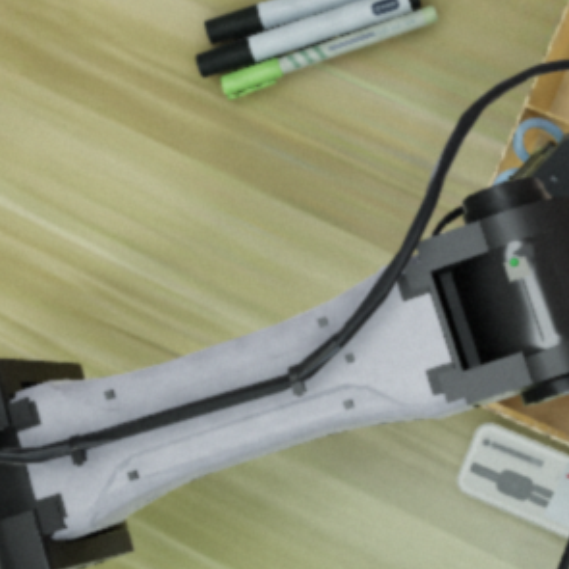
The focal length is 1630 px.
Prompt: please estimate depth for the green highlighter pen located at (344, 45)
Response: 1011 mm

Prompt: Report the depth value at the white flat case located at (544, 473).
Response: 956 mm

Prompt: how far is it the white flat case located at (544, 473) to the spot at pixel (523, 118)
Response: 210 mm

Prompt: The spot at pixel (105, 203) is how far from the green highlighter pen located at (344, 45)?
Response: 184 mm

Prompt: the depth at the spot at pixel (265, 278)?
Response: 1020 mm

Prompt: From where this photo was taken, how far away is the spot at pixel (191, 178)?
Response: 1035 mm

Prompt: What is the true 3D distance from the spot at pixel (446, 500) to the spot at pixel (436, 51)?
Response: 278 mm

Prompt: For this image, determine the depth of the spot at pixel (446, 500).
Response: 985 mm

